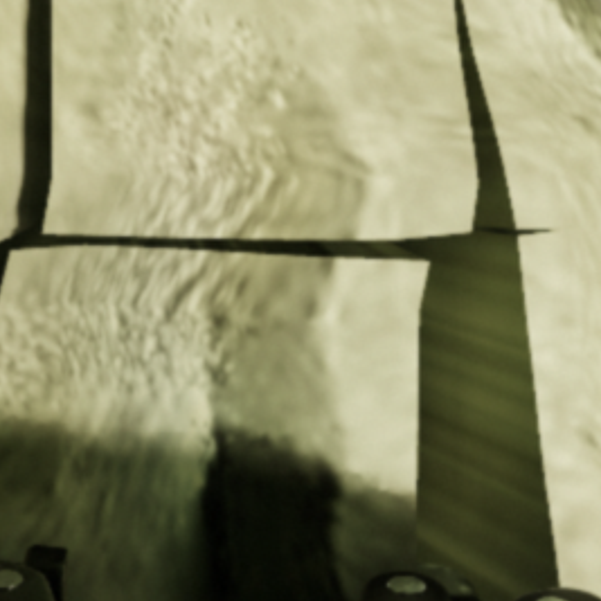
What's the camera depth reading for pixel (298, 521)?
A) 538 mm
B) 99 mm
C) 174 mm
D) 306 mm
C) 174 mm
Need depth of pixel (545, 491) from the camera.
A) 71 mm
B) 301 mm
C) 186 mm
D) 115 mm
C) 186 mm
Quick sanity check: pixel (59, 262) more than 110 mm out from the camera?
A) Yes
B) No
A) Yes
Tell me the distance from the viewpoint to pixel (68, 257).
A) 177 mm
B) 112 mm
A) 177 mm
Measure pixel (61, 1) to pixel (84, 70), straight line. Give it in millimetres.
10 mm
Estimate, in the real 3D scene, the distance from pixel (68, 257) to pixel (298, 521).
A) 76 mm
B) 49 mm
B) 49 mm
